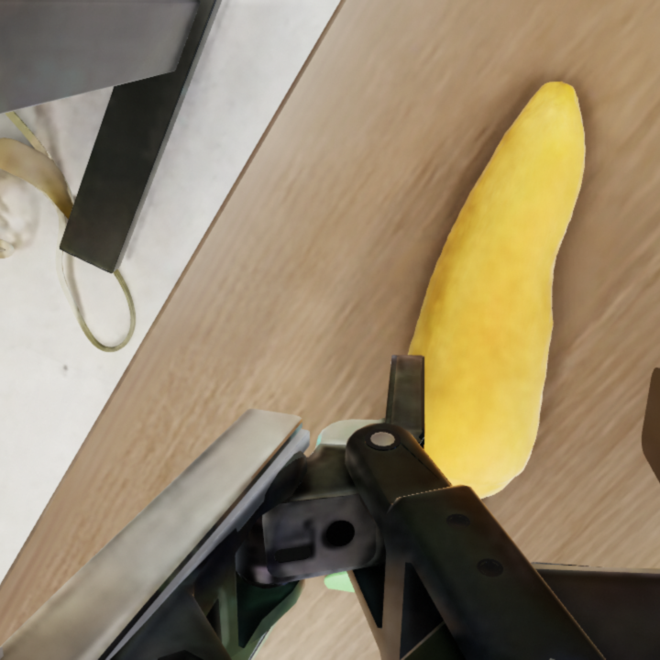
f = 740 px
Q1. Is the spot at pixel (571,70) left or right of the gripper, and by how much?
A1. Right by 1.1 cm.

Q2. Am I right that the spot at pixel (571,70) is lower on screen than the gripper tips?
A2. No.

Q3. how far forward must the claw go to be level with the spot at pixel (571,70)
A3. 3.7 cm.

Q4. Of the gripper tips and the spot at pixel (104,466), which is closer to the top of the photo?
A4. The gripper tips.

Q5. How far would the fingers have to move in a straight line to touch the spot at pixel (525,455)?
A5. 2.9 cm.

